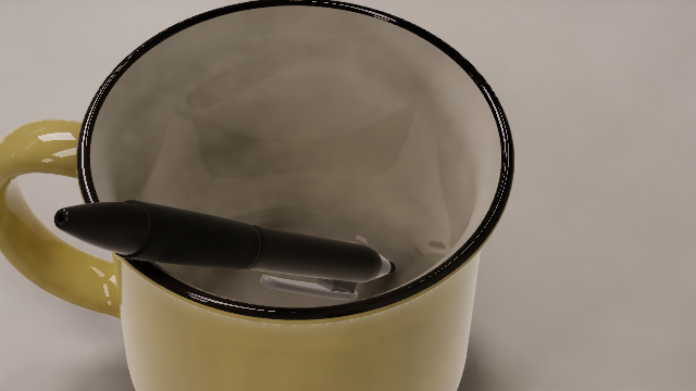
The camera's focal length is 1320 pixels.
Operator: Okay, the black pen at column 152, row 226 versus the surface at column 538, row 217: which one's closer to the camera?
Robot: The black pen at column 152, row 226 is nearer.
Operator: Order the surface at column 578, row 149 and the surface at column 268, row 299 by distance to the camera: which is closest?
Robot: Going with the surface at column 268, row 299.
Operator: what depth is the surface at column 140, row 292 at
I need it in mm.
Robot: Close to 286 mm.
